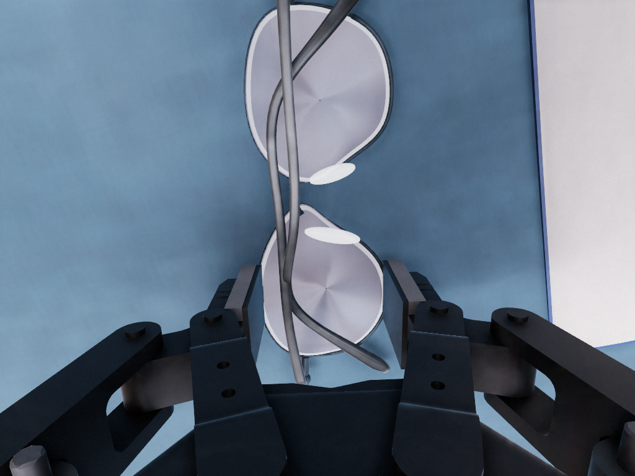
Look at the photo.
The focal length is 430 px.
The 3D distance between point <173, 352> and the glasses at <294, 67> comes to 8 centimeters.
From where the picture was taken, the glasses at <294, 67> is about 12 centimeters away.
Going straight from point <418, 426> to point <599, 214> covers 12 centimeters.
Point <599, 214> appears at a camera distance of 15 centimeters.
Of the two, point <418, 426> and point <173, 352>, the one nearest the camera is point <418, 426>.
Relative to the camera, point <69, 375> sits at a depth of 9 centimeters.
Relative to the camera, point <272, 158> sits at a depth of 13 centimeters.
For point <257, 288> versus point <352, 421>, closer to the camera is point <352, 421>.
